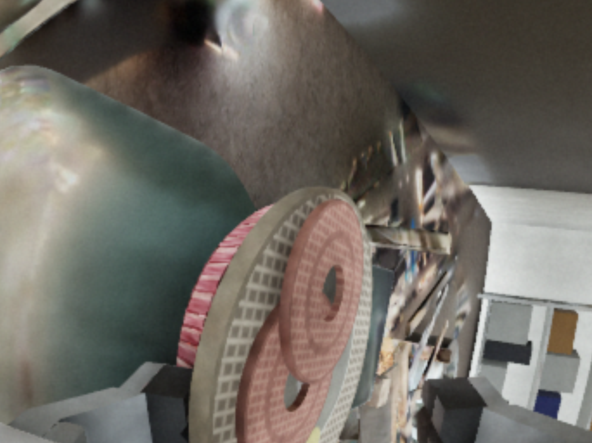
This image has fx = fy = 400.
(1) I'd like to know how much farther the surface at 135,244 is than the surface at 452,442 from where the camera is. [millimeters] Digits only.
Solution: 41
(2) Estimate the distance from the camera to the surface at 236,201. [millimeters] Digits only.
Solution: 166
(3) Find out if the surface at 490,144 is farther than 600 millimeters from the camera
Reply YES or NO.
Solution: YES
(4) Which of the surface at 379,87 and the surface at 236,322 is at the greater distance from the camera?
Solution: surface at 379,87
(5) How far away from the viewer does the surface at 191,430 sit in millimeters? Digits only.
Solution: 70
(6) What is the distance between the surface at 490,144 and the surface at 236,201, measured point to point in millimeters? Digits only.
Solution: 1193
